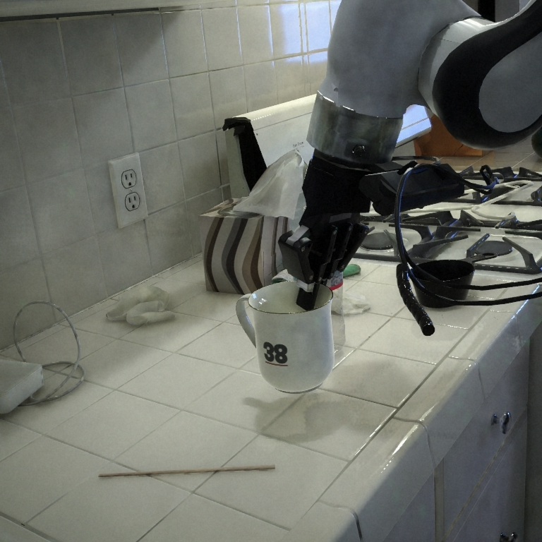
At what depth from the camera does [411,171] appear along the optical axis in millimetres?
628

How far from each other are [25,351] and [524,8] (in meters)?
0.788

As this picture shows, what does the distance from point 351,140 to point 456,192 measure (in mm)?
124

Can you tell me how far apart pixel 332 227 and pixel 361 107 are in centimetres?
13.0

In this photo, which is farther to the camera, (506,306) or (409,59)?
(506,306)

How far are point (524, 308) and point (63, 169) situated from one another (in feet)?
2.346

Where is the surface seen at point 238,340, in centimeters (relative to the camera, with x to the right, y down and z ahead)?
(-4.5, 9.7, 98.5)

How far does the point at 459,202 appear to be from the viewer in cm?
157.9

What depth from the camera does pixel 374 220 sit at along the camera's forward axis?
1.533 metres

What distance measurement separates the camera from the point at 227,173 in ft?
4.645

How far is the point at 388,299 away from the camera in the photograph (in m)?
1.074

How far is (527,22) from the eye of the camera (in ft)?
1.826

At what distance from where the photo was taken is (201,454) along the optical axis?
732mm

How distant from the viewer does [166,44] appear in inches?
48.46

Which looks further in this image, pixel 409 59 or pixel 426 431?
pixel 426 431

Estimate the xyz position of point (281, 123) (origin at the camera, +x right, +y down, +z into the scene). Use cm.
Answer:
(2.1, -28.6, 136.6)

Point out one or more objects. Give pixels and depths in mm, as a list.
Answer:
- wooden chopstick (115, 474): 709 mm
- burner grate (420, 254): 1248 mm
- pulled tissue (274, 195): 1103 mm
- white mug (298, 348): 716 mm

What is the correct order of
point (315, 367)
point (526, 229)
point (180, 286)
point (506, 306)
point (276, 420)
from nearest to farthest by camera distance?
1. point (315, 367)
2. point (276, 420)
3. point (506, 306)
4. point (180, 286)
5. point (526, 229)
